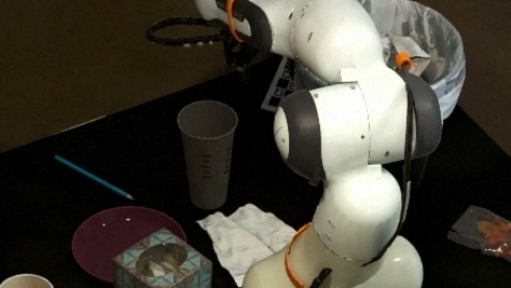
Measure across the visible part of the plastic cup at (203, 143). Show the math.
True size ≈ 18.2 cm
Edges: (194, 204), (210, 100)
Apparent size = sqrt((210 - 194)^2 + (204 - 100)^2) = 105 px
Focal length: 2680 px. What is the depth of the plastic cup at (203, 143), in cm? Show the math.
Distance from the camera = focal length * true size / apparent size = 2680 * 18.2 / 105 = 464.5 cm
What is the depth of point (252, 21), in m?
3.584
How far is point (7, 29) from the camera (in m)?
4.427
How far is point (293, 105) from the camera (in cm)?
340.6
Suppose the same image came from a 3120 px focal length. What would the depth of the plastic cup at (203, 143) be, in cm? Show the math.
Distance from the camera = focal length * true size / apparent size = 3120 * 18.2 / 105 = 540.8 cm
